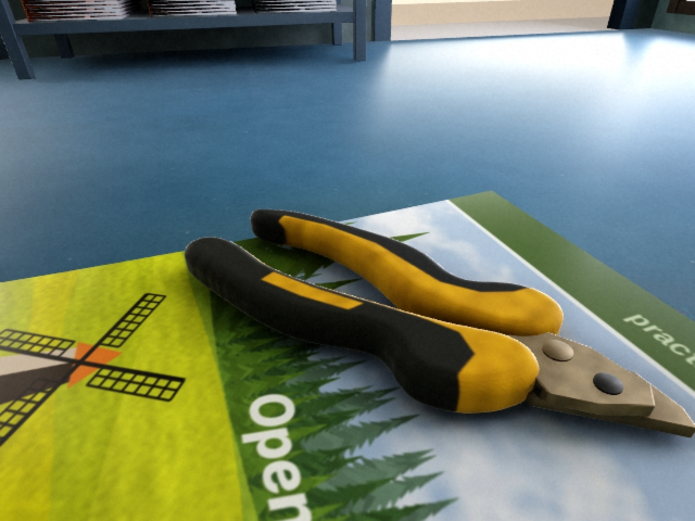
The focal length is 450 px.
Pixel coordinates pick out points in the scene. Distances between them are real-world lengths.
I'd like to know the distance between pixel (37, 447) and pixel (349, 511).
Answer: They're about 8.6 centimetres apart.
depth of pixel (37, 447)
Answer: 12.2 centimetres or so.
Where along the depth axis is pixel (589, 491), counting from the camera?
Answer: 10.7 centimetres.
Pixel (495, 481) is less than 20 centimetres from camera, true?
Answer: Yes.
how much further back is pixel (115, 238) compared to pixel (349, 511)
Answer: Roughly 32.6 centimetres.
